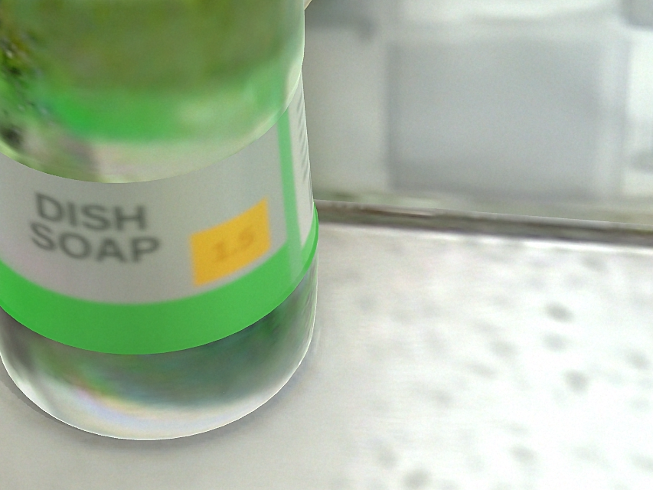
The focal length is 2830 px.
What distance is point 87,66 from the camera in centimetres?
82.0

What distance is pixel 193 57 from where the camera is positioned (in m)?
0.824

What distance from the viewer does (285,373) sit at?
37.05 inches

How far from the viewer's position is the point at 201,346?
0.901m

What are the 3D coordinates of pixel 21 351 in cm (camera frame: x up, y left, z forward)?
(-3.5, 9.9, 92.2)

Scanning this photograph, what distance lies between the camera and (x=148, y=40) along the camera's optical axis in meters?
0.817

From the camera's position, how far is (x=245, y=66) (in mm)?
840

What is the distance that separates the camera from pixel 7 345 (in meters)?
0.931

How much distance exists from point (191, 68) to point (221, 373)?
128 mm

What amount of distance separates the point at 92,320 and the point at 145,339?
1.8 centimetres

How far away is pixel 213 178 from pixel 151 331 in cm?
6.1

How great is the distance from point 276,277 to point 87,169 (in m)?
0.087

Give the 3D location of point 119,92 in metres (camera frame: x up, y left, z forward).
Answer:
(0.045, 0.061, 0.826)

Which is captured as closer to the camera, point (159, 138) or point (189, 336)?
point (159, 138)

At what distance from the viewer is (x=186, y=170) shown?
85.4 cm

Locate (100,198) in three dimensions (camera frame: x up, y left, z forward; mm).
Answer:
(14, 68, 857)

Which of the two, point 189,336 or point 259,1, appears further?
point 189,336

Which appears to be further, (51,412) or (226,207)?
(51,412)

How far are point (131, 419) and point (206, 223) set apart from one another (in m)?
0.085

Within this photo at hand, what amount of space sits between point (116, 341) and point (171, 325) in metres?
0.019

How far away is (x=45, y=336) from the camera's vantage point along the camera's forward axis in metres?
0.905
